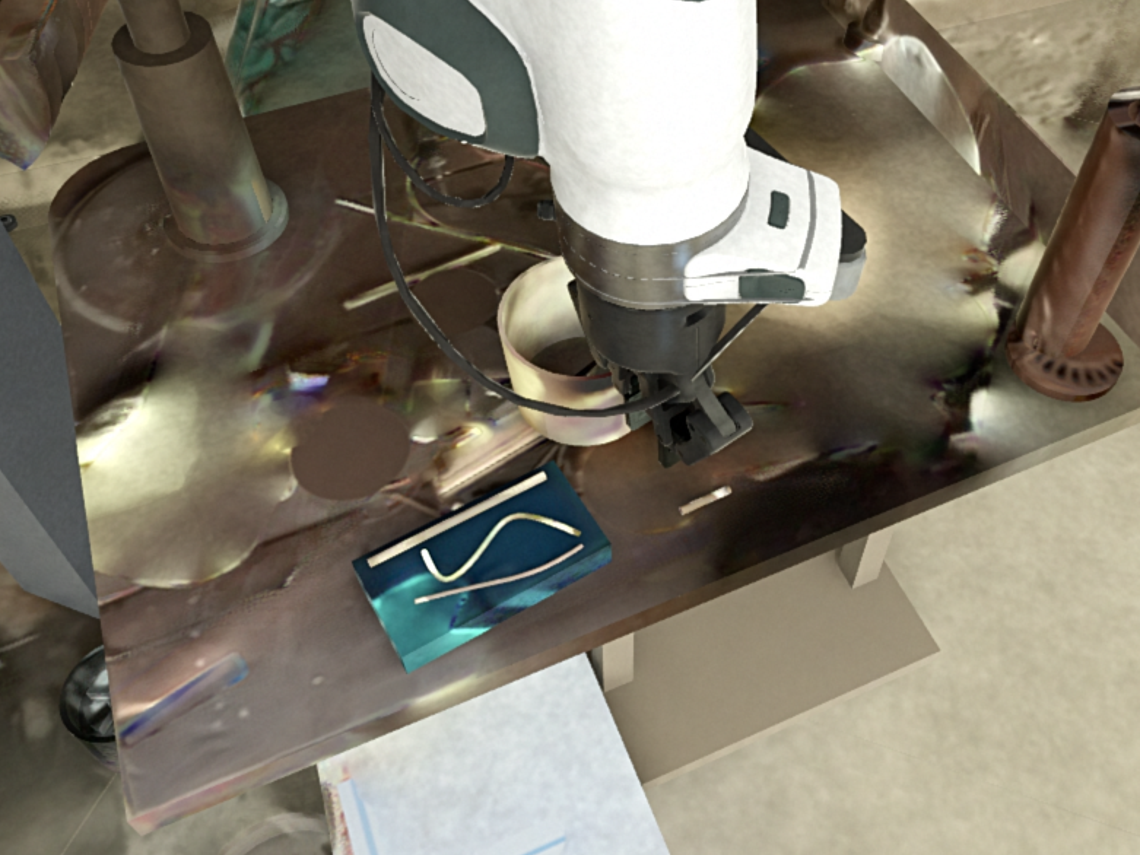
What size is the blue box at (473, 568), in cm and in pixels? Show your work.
Physical size ≈ 13.8 cm
Endpoints: (378, 618), (587, 509)
Size in the image = sqrt((587 - 378)^2 + (618 - 509)^2) = 236 px
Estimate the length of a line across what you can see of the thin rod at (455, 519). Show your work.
Physical size ≈ 11.7 cm
Endpoints: (369, 563), (544, 475)
Size in the image = sqrt((544 - 369)^2 + (563 - 475)^2) = 196 px
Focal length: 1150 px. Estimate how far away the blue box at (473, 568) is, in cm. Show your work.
Depth = focal length * physical size / size in the image = 1150 * 13.8 / 236 = 67.2 cm
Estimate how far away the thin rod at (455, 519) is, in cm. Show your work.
Depth = focal length * physical size / size in the image = 1150 * 11.7 / 196 = 68.6 cm
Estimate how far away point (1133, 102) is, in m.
0.70
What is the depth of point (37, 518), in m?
1.22
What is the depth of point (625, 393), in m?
0.67
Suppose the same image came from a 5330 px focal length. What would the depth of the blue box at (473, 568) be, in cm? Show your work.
Depth = focal length * physical size / size in the image = 5330 * 13.8 / 236 = 311.7 cm
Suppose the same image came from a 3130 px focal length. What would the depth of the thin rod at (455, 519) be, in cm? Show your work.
Depth = focal length * physical size / size in the image = 3130 * 11.7 / 196 = 186.8 cm
